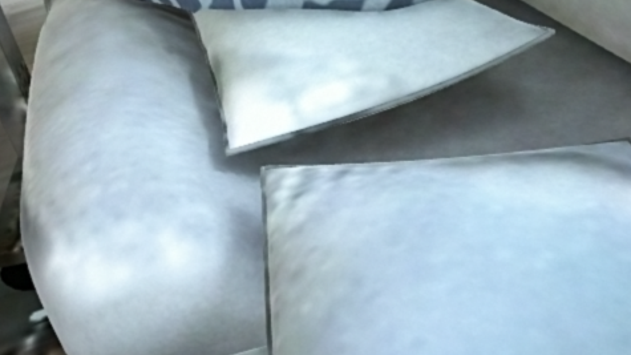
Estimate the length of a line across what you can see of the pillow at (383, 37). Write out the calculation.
True size ≈ 31.4 cm
Endpoints: (212, 82), (491, 9)
Apparent size = √((491 − 212)² + (82 − 9)²) = 288 px
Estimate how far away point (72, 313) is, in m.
0.530
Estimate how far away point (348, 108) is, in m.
0.600
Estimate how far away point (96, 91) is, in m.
0.692
